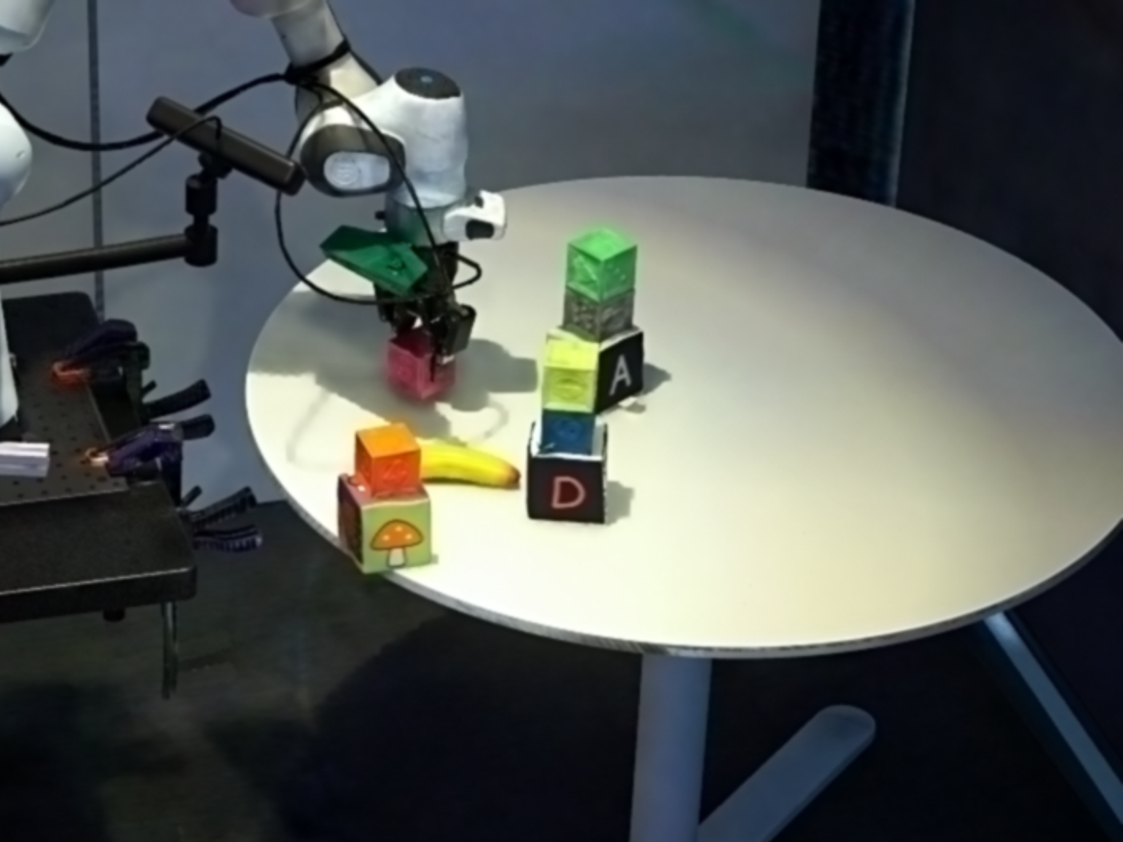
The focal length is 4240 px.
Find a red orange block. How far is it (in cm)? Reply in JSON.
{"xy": [377, 463], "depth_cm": 431.8}
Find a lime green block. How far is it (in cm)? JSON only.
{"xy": [563, 390], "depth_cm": 437.5}
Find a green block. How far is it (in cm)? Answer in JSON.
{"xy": [591, 254], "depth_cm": 454.9}
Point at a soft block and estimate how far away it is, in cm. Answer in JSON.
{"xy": [558, 490], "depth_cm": 442.8}
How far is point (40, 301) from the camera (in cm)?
477.7
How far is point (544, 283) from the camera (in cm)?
487.1
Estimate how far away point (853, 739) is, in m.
5.36
